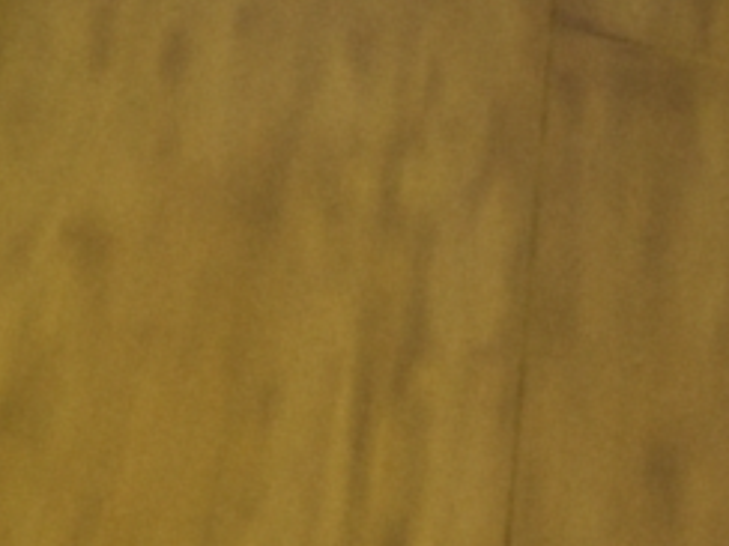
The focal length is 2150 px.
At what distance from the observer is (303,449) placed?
1.476ft

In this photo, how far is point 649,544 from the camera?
0.456m

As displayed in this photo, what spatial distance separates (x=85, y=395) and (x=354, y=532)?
62 mm

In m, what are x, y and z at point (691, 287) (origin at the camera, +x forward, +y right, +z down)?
(0.505, 0.074, 0.004)

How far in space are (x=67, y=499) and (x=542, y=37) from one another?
0.189 meters

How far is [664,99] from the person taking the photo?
0.542 meters

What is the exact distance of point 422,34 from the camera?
0.538 m

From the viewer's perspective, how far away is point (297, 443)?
451mm

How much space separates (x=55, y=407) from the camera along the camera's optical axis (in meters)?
0.441

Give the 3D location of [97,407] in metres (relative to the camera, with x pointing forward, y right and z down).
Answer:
(0.444, -0.055, 0.028)

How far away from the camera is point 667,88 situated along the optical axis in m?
0.545

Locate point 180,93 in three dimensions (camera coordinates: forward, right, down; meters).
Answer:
(0.506, -0.043, -0.042)

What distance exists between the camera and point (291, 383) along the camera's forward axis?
0.460m

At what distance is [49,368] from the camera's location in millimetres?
447
